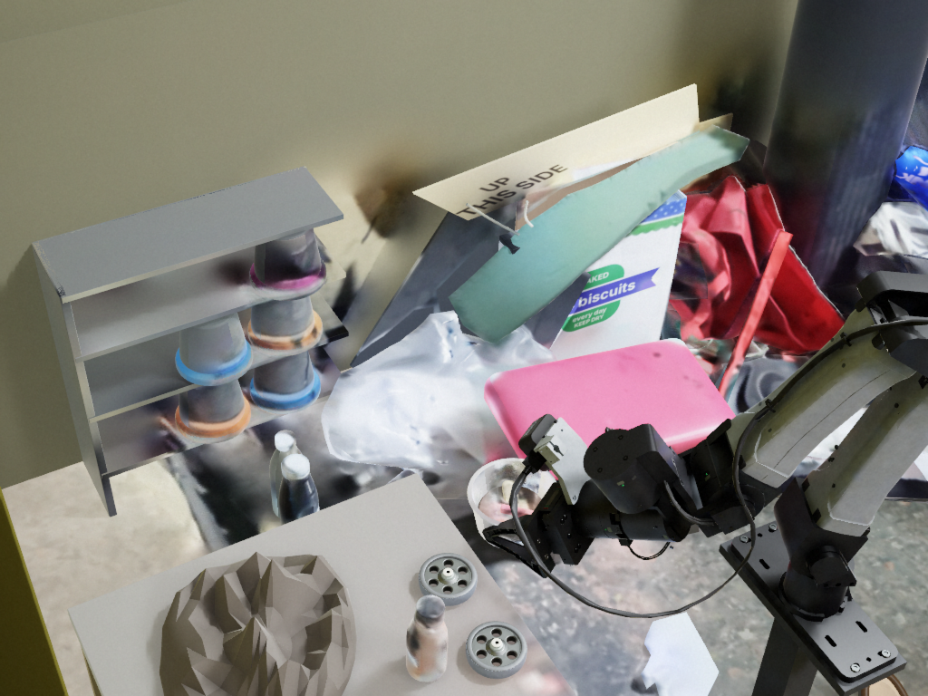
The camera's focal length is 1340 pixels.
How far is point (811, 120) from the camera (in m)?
1.97
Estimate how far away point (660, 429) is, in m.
1.79
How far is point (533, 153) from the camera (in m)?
1.88
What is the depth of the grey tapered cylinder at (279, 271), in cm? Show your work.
True size: about 10.3 cm
Edges: (250, 281), (321, 258)
Size in the image = sqrt((321 - 250)^2 + (281 - 258)^2) = 75 px
Distance = focal length * true size / size in the image = 1340 * 10.3 / 75 = 184.0 cm
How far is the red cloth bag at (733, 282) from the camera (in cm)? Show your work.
True size: about 20.4 cm
Edges: (679, 314), (792, 249)
Size in the image = sqrt((792 - 679)^2 + (314 - 249)^2) = 130 px
Distance = focal length * true size / size in the image = 1340 * 20.4 / 130 = 210.3 cm
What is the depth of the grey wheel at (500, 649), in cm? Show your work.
True size: about 5.5 cm
Edges: (465, 649), (527, 649)
Size in the image = 527 - 465 = 62 px
Distance = focal length * true size / size in the image = 1340 * 5.5 / 62 = 118.9 cm
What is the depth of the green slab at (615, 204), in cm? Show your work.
True size: about 49.1 cm
Edges: (461, 322), (718, 126)
Size in the image = sqrt((718 - 461)^2 + (322 - 126)^2) = 323 px
Distance = focal length * true size / size in the image = 1340 * 49.1 / 323 = 203.7 cm
